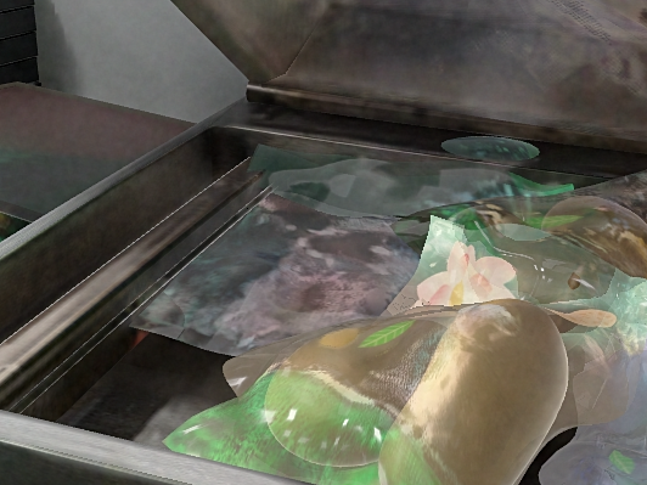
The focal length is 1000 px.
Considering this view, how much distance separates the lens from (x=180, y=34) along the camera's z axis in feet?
4.112

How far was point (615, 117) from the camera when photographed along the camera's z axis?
0.762 m

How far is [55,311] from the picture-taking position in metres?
0.578

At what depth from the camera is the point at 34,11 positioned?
1.430m

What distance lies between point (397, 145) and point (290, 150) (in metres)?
0.091

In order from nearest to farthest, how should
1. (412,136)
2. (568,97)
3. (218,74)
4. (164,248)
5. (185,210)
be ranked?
(164,248) < (185,210) < (568,97) < (412,136) < (218,74)

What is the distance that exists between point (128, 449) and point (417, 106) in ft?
1.624

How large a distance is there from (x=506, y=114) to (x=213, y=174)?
9.87 inches

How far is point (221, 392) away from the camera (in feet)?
1.971

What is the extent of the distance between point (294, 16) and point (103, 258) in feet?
0.806

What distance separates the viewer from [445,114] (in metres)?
0.842

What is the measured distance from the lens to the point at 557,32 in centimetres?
74.6

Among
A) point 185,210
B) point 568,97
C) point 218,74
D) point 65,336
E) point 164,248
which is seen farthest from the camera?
point 218,74

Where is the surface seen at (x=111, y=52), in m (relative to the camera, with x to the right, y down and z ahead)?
(-0.282, -0.252, 1.349)

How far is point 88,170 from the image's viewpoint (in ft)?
3.336

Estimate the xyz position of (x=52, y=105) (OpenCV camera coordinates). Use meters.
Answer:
(-0.332, -0.169, 1.250)

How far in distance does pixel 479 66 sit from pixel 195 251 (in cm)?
27.5

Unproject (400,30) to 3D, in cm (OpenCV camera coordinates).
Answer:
(6.1, -16.8, 79.6)

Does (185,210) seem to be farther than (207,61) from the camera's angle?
No

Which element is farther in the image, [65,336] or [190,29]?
[190,29]

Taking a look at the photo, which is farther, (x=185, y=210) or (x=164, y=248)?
(x=185, y=210)

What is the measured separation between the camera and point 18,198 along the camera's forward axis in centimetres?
93.4

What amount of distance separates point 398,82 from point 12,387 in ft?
1.395
